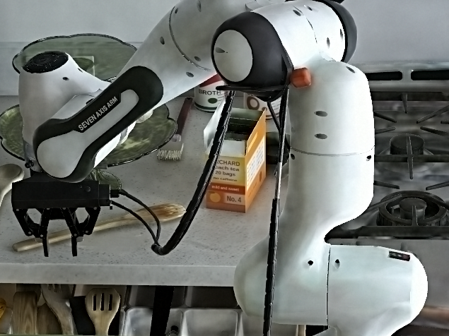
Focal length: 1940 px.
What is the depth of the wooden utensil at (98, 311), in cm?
312.9
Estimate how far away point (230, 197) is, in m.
3.22
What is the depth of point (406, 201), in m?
3.21
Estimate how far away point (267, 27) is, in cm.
247.2
